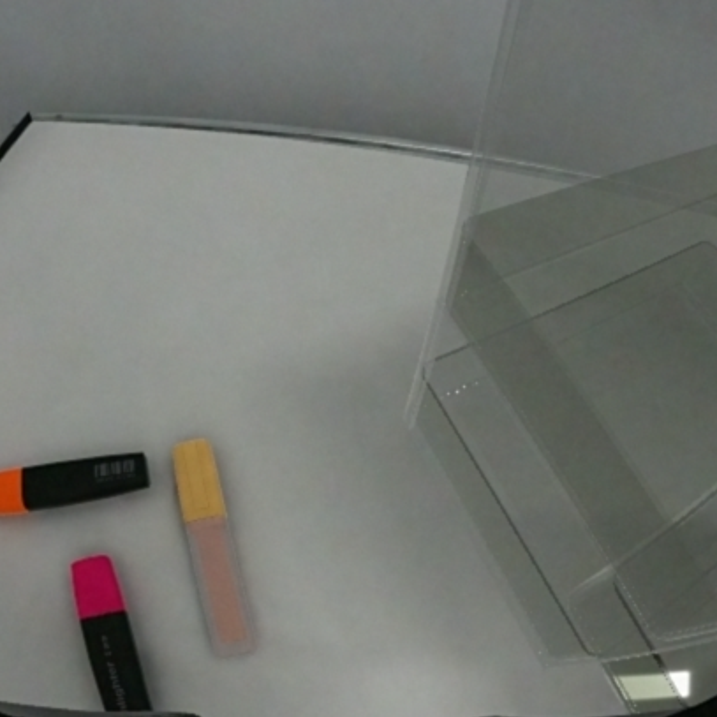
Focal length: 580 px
[request] Would the hand remain short of the orange-capped black highlighter seen at x=41, y=495 following a 0.087 m forward move along its axis? Write 1 for yes and 0 for no.
[reply] 1
[request] how far do I still have to push forward to be even with the yellow-capped highlighter seen at x=217, y=594
Give it in m.
[reply] 0.153 m
[request] Sighting down the gripper, is the yellow-capped highlighter seen at x=217, y=594 within 0.045 m of that line? Write 1 for yes and 0 for no.
[reply] 0
[request] The distance from the gripper fingertips to the pink-capped black highlighter seen at x=108, y=643 is what (m)?
[reply] 0.196 m
